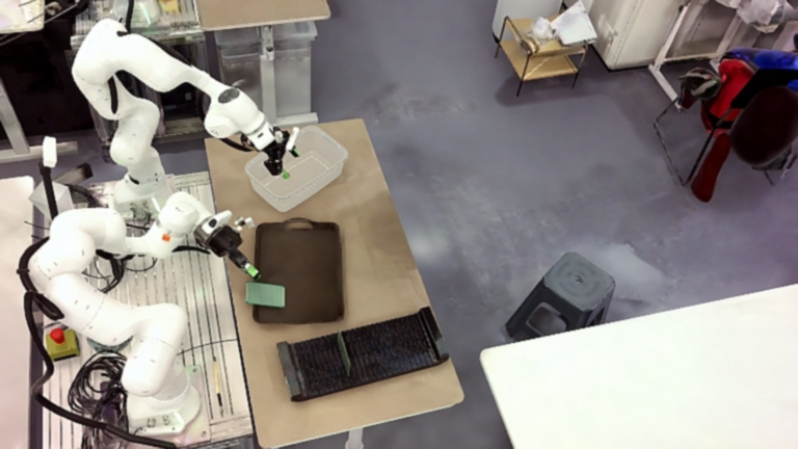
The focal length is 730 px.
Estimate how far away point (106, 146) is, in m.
3.645
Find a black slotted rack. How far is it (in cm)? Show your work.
Position in the image: (428, 331)
Edge pixels: (283, 374), (440, 333)
Size in pixels = √((440 - 283)² + (374 - 333)²) = 162 px
True size ≈ 48.1 cm
Depth = focal length · true size / size in pixels = 730 · 48.1 / 162 = 216.7 cm
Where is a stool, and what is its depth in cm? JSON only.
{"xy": [582, 309], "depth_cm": 293.5}
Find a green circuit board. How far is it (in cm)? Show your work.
Position in the image: (277, 293)
Edge pixels: (246, 292), (284, 296)
Size in pixels = √((284 - 246)² + (296 - 292)²) = 38 px
True size ≈ 11.9 cm
Depth = focal length · true size / size in pixels = 730 · 11.9 / 38 = 228.6 cm
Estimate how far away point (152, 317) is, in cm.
188.2
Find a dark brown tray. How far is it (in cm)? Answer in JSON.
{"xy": [283, 253], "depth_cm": 241.2}
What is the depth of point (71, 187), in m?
2.646
